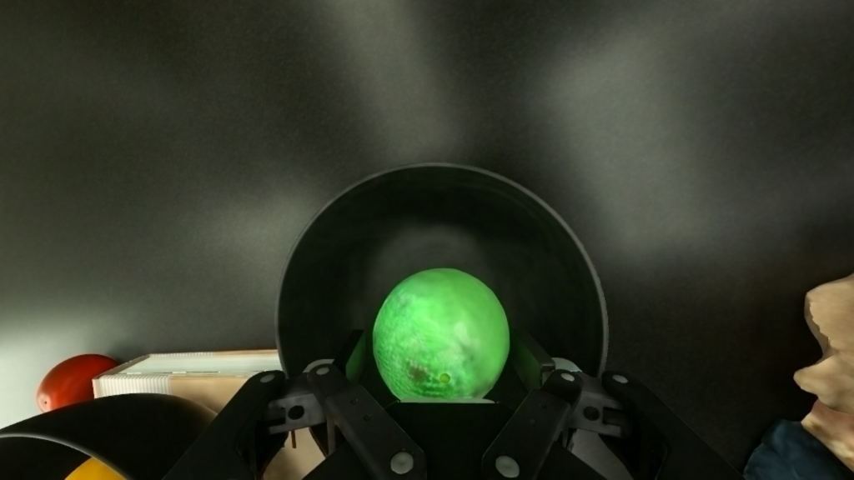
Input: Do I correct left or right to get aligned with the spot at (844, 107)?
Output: right
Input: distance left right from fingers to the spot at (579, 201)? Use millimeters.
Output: 99 mm right
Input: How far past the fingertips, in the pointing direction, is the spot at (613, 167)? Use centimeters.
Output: 2.3 cm
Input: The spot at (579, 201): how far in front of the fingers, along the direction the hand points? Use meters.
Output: 0.024 m
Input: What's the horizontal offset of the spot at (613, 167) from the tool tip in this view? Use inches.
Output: 4.8 in right
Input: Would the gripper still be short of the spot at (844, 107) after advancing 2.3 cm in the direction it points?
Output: no
